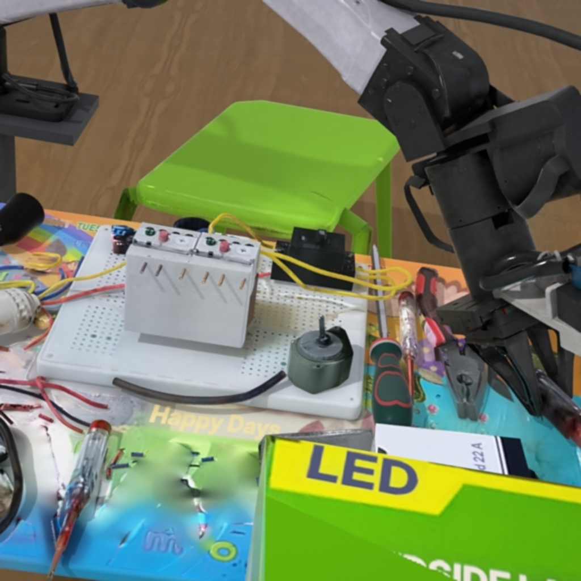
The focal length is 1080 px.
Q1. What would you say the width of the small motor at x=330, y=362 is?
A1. approximately 5.8 cm

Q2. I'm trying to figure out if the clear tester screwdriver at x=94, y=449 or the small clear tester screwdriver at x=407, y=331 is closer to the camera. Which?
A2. the clear tester screwdriver

